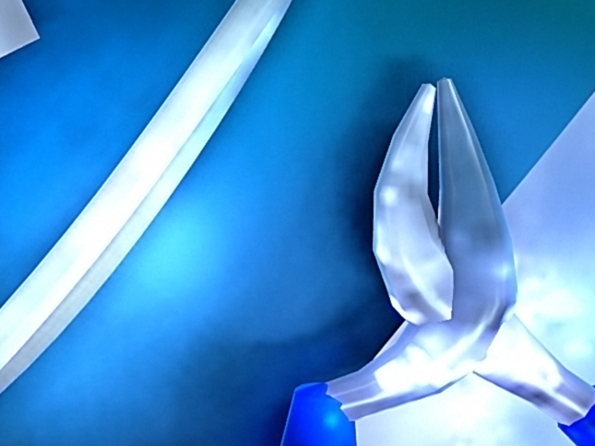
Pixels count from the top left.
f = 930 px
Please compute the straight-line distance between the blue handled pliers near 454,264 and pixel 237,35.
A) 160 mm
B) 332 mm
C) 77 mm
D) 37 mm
D)
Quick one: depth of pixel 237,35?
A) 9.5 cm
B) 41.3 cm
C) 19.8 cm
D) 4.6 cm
A)
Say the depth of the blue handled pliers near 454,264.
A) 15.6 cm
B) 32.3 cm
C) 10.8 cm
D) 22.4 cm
C)
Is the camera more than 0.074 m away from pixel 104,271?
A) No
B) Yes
B)
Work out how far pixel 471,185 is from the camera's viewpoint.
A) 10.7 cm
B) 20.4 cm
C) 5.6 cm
A)
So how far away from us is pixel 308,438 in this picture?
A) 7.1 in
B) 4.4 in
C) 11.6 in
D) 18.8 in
B)
